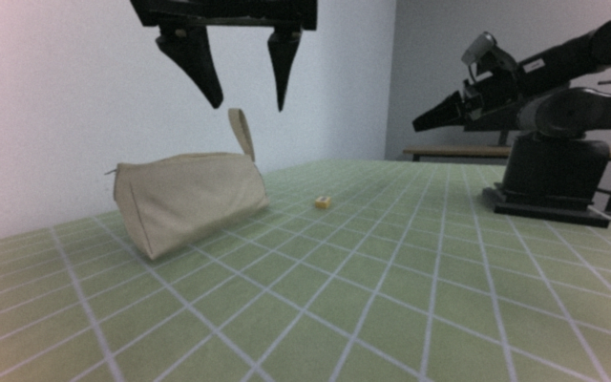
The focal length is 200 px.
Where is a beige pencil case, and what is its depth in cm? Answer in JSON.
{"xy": [145, 196], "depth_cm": 21.0}
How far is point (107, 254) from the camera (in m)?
0.238
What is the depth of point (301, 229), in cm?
28.6
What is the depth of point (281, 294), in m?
0.170
